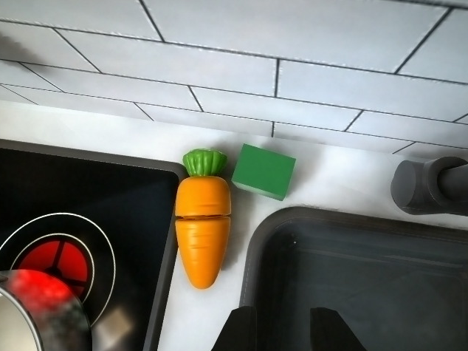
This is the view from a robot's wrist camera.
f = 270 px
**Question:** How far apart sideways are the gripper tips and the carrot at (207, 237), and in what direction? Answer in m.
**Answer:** 0.046 meters left.

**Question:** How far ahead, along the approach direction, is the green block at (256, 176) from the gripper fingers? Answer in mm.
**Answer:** 54 millimeters.

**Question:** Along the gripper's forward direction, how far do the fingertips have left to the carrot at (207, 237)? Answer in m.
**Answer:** 0.045 meters.

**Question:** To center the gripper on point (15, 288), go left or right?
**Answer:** Left.

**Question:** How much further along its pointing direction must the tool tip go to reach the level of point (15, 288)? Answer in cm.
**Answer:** 2.6 centimeters.

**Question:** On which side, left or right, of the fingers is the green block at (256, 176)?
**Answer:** Left.

